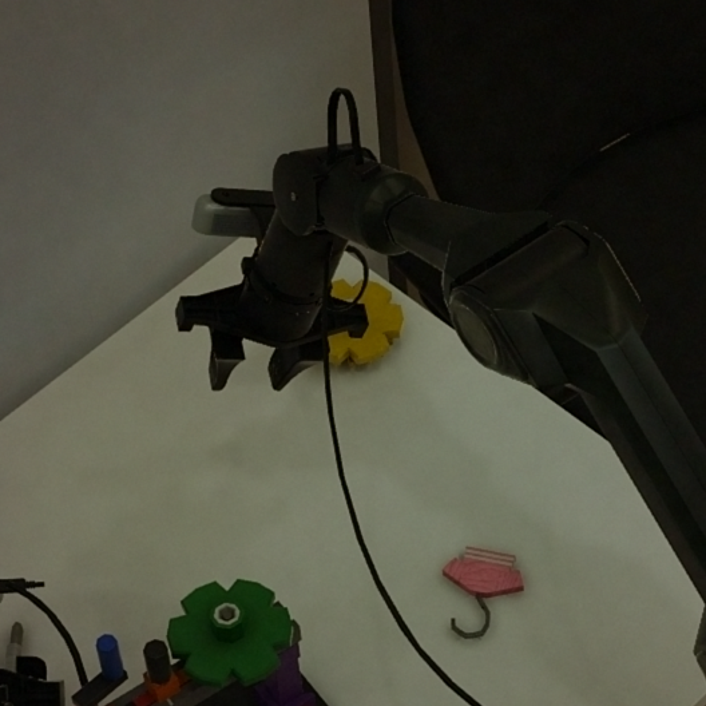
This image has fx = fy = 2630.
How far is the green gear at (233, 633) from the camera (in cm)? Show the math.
Real span ~ 8.9 cm
Opposite edges: (165, 637), (292, 630)
Span in the image = sqrt((292 - 165)**2 + (637 - 630)**2) = 127 px
Distance = focal length * real span / span in the image = 2630 * 8.9 / 127 = 184.3 cm
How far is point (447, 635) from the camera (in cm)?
202.6
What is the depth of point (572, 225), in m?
1.660
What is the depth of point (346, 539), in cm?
208.0
